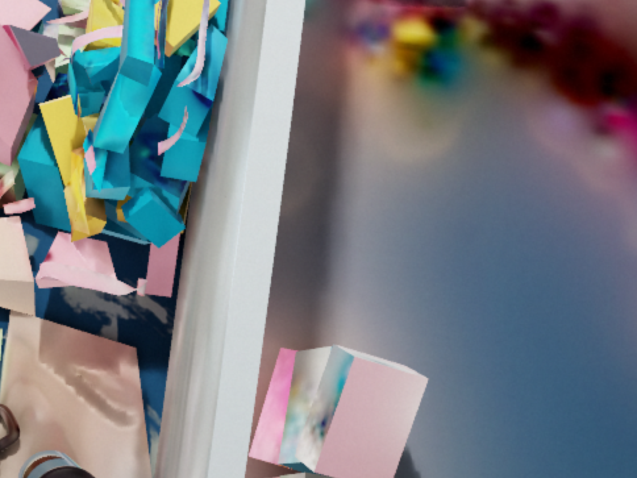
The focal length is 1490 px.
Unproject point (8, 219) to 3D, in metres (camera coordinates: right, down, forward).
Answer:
(-0.317, -0.020, 1.527)

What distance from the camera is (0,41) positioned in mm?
1454

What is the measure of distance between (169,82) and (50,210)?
8.33 inches

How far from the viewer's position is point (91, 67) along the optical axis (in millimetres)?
1414

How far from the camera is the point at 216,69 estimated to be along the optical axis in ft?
4.553

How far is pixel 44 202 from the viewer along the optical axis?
1554mm

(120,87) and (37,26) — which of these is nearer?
(120,87)

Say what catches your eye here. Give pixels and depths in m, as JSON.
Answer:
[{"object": "peach box", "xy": [3, 287], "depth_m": 1.531}]

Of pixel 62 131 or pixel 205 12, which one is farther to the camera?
pixel 62 131

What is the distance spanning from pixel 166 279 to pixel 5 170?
0.657ft

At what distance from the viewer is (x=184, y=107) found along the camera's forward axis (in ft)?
4.572

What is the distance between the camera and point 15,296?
1.543 m

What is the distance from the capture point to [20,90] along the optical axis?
1481 mm

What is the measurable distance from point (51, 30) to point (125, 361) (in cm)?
36.6

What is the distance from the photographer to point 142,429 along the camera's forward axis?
157.3cm

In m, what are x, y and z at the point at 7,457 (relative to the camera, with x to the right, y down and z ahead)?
(-0.321, 0.225, 1.543)

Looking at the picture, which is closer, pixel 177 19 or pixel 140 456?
pixel 177 19

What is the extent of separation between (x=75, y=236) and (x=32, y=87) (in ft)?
0.511
